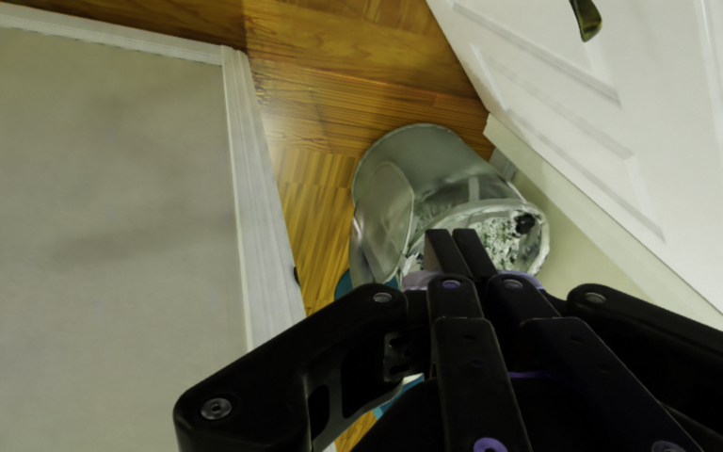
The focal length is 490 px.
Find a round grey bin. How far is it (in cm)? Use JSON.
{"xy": [396, 184], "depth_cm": 136.9}
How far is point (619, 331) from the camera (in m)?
0.111
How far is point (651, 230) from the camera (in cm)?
93.8
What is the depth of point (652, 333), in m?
0.107
